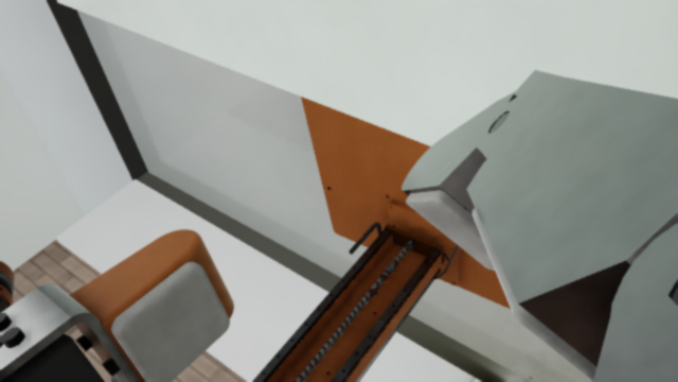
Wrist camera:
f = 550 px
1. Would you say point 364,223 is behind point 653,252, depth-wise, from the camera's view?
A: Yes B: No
A
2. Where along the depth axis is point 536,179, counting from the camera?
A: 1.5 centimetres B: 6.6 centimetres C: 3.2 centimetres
B
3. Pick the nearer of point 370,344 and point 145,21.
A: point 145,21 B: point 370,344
A
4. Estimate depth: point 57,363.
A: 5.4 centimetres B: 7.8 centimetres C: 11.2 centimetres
C
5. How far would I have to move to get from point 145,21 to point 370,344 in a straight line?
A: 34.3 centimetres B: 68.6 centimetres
B
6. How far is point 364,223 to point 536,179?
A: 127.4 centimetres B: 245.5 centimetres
A
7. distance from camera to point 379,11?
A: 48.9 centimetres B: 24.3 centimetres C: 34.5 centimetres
C
